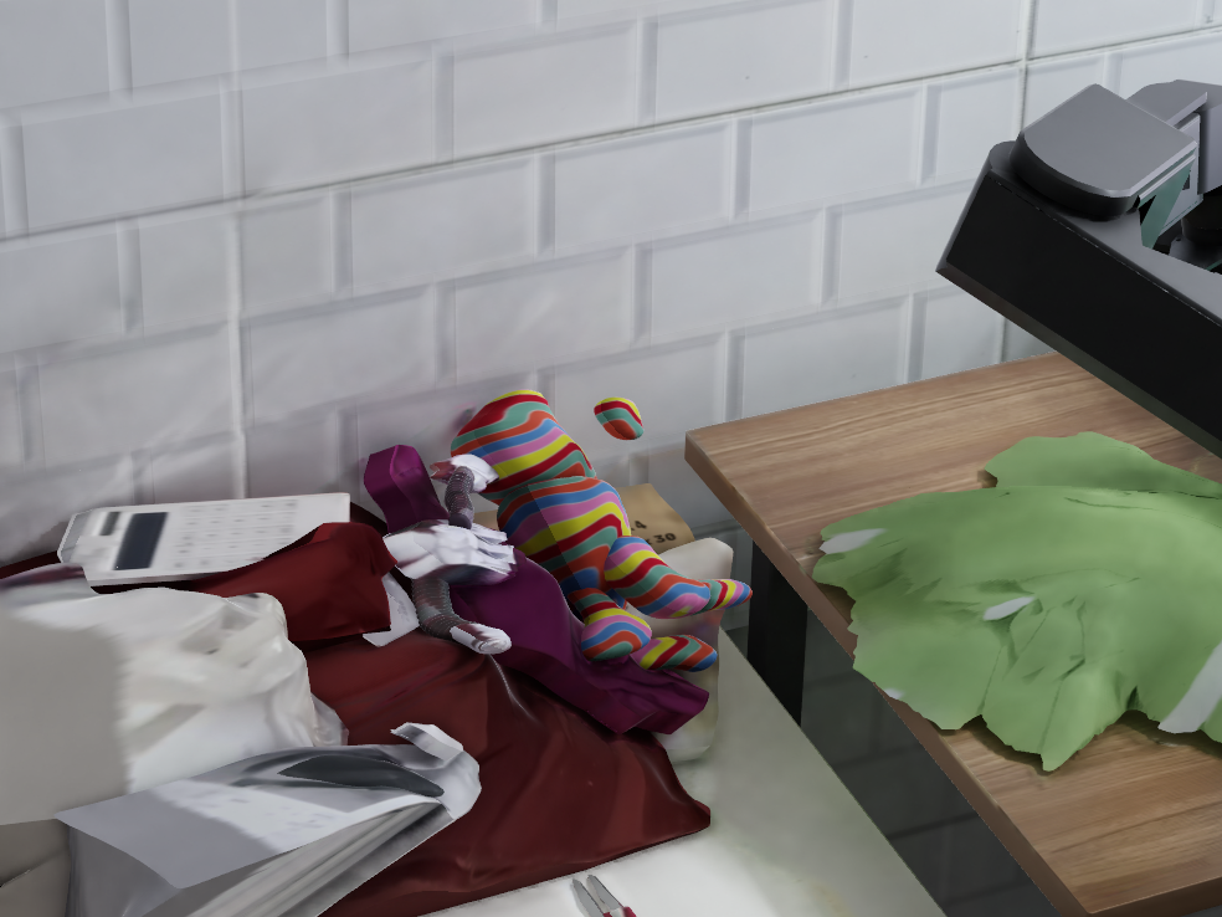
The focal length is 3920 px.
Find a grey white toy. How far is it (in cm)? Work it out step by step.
Position in the image: (463, 556)
Opposite edges: (408, 577), (507, 544)
Size in pixels = √((507 − 408)² + (577 − 544)²) = 104 px
Real size ≈ 7.5 cm
Distance = focal length × real size ÷ size in pixels = 3920 × 7.5 ÷ 104 = 282.7 cm
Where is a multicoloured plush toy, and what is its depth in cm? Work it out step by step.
Position in the image: (579, 538)
Opposite edges: (460, 431), (712, 664)
Size in pixels = √((712 − 460)² + (664 − 431)²) = 343 px
Real size ≈ 25.8 cm
Distance = focal length × real size ÷ size in pixels = 3920 × 25.8 ÷ 343 = 294.9 cm
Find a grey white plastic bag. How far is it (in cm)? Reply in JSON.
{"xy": [195, 871], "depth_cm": 245.9}
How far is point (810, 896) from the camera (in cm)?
265.9
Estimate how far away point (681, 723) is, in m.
2.74
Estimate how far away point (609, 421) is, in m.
2.80
